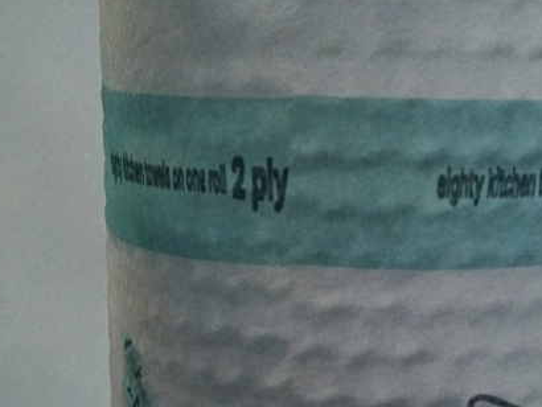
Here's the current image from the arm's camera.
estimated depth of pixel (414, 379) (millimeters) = 118
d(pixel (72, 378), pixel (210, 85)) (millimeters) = 348
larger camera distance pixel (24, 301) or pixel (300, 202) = pixel (24, 301)
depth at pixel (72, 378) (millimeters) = 444
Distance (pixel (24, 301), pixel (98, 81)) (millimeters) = 104
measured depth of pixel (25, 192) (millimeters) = 448
